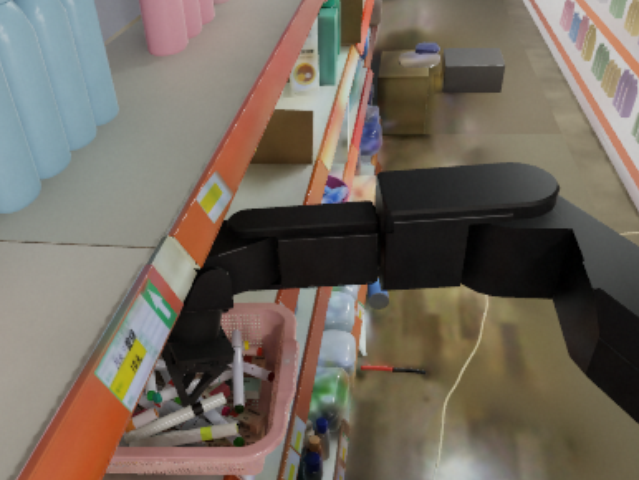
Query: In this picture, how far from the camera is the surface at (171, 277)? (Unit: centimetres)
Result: ~44.8 centimeters
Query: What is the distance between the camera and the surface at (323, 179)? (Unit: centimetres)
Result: ~138.0 centimeters
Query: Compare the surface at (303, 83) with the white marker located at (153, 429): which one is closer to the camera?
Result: The white marker located at (153, 429)
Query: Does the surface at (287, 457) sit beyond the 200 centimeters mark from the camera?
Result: No
